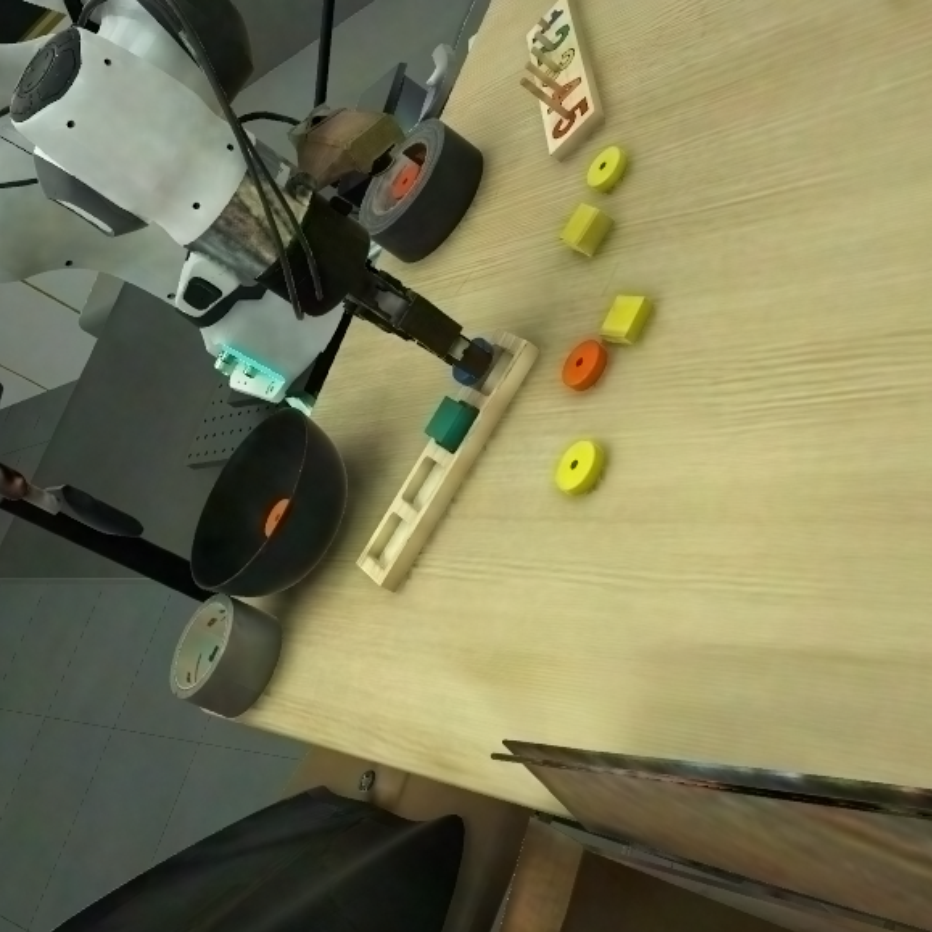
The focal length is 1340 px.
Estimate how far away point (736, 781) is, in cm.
56.7
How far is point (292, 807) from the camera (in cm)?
142.2
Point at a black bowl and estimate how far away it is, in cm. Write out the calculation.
Location: (269, 569)
Endpoints: (231, 595), (317, 424)
Apparent size = √((317 - 231)² + (595 - 424)²) = 191 px
Physical size ≈ 15.6 cm
Distance = focal length × physical size / apparent size = 1340 × 15.6 / 191 = 109.4 cm
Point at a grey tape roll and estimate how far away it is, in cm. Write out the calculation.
Location: (248, 652)
Endpoints: (205, 707), (247, 603)
Apparent size = √((247 - 205)² + (707 - 603)²) = 112 px
Physical size ≈ 9.1 cm
Distance = focal length × physical size / apparent size = 1340 × 9.1 / 112 = 108.9 cm
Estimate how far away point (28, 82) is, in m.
0.827
